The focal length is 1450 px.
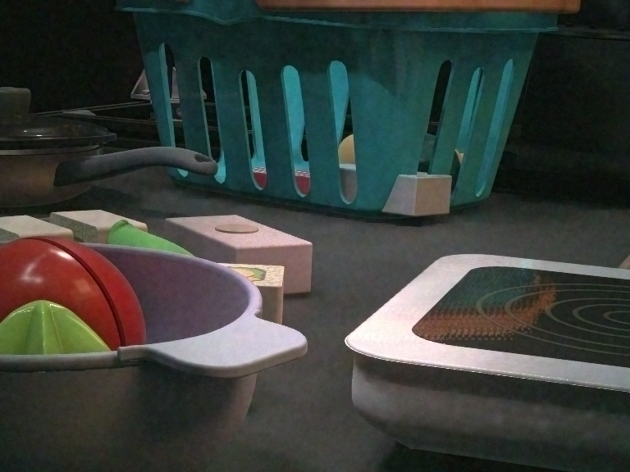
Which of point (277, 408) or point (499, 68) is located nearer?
point (277, 408)

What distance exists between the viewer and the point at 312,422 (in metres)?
0.43

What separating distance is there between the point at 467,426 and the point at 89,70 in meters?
0.85

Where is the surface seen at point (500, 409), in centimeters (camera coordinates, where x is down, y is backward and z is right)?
(4.3, -36.3, 4.7)

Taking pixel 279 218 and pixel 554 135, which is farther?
pixel 554 135

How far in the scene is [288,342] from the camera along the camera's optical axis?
320 millimetres

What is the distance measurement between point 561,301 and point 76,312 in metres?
0.16

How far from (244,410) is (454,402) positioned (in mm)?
57

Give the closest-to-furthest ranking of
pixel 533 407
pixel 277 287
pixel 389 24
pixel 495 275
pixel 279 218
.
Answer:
pixel 533 407, pixel 495 275, pixel 277 287, pixel 389 24, pixel 279 218

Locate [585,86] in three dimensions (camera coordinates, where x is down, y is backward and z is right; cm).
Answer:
(-9.3, -89.8, 16.7)

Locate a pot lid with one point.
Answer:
[17,133]

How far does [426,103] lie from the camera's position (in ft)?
2.52

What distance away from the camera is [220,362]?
0.988ft

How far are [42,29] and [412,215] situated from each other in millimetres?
445

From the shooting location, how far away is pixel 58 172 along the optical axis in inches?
30.14

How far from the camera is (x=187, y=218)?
25.29 inches

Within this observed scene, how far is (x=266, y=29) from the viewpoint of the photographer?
784 mm

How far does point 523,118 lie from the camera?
37.55 inches
